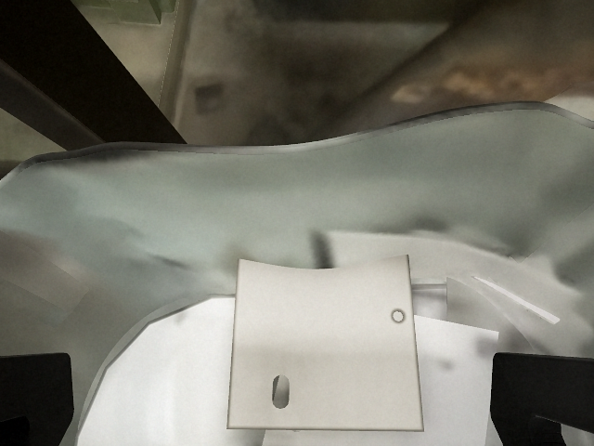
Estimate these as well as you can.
* **the spot at 44,320 distance to camera:** 17.7 centimetres
* **the small silver plate at 286,319 distance to camera:** 17.3 centimetres
* **the spot at 391,417 camera depth:** 16.0 centimetres
* **the spot at 154,396 depth (from camera):** 18.6 centimetres
* **the small silver plate at 286,319 to the spot at 154,396 dist:** 6.8 centimetres
* **the spot at 201,162 depth estimate:** 12.6 centimetres
* **depth to the spot at 463,217:** 16.2 centimetres
